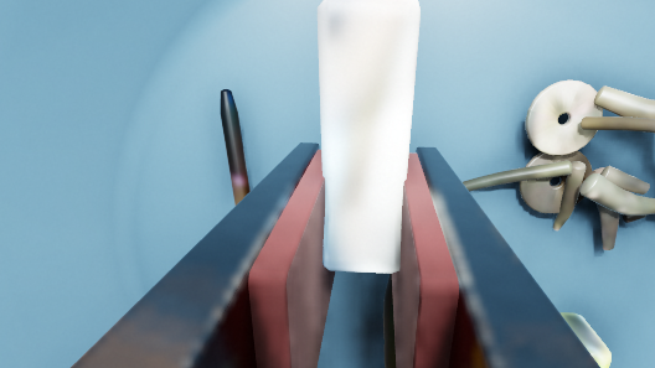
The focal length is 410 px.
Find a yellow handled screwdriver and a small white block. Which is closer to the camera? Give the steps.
Yellow handled screwdriver: pixel (236, 144), depth ≈ 11.5 cm
Small white block: pixel (364, 229), depth ≈ 5.6 cm
Depths: 5.6 < 11.5
Answer: small white block
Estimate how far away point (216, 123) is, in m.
0.118
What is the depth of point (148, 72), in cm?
11.0
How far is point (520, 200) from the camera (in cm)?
12.3
